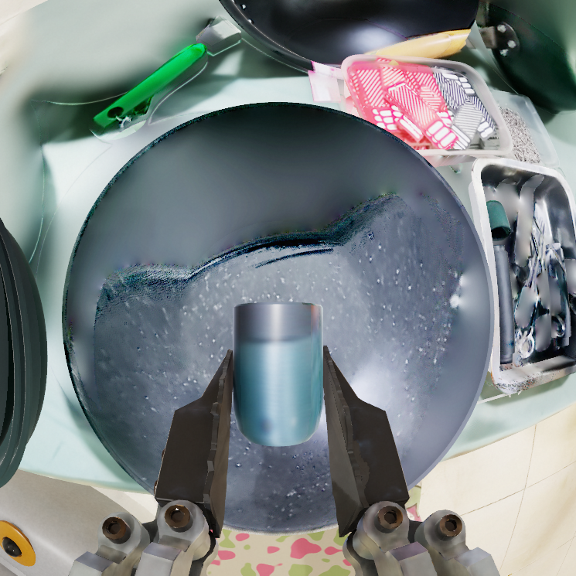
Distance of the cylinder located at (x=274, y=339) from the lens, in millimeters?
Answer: Close to 91mm.
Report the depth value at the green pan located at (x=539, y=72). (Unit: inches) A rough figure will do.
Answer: It's roughly 11in from the lens.
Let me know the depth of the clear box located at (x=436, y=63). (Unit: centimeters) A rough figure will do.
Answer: The depth is 28cm.
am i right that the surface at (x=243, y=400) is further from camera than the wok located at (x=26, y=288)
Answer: No
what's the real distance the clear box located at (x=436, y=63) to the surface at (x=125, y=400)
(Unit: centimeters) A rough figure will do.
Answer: Estimated: 47cm.
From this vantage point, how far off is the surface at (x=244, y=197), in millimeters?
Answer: It's roughly 276mm from the lens.
